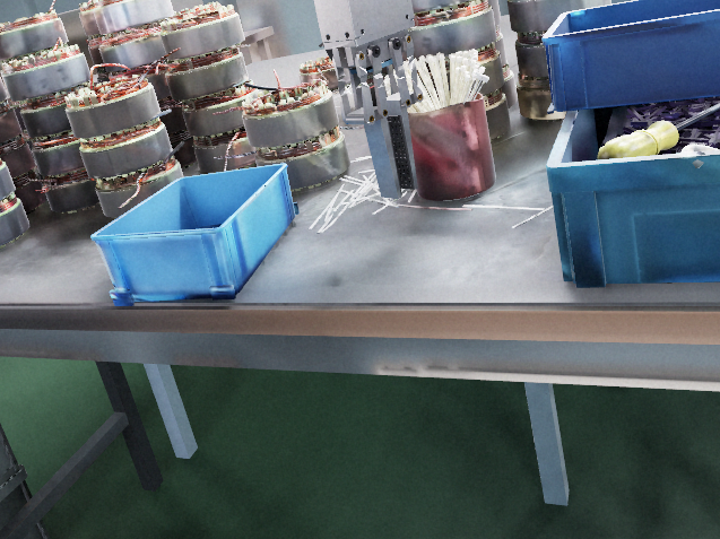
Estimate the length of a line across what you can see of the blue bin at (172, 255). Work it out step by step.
True size ~ 19.6 cm
Edges: (99, 253), (288, 226)
Apparent size = sqrt((288 - 99)**2 + (253 - 226)**2) = 191 px
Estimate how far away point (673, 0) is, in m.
0.654
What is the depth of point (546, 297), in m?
0.517
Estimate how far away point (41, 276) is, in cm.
82.9
